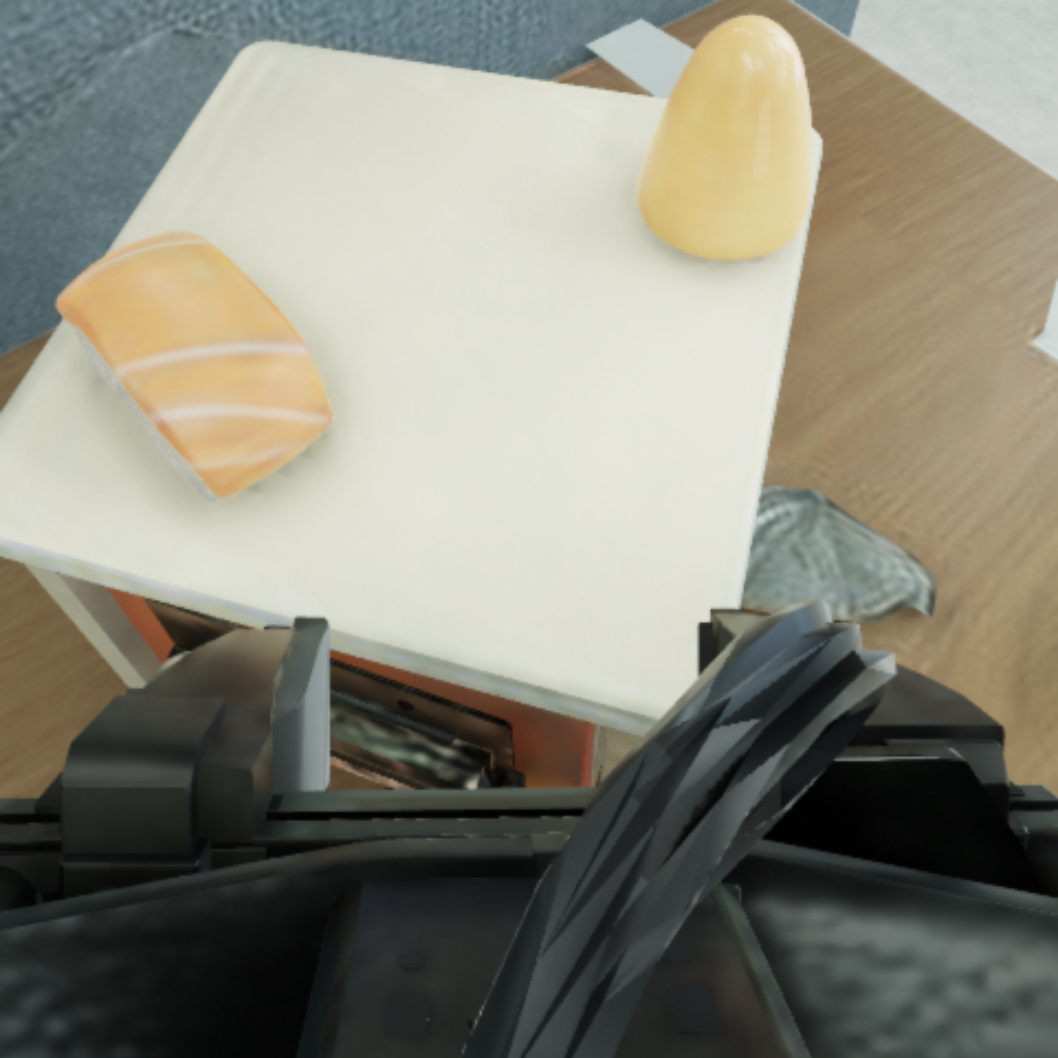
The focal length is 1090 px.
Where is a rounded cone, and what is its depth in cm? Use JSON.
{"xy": [724, 104], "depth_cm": 20.3}
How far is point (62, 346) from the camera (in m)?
0.22
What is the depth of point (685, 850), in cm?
2.9
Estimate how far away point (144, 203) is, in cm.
24.5
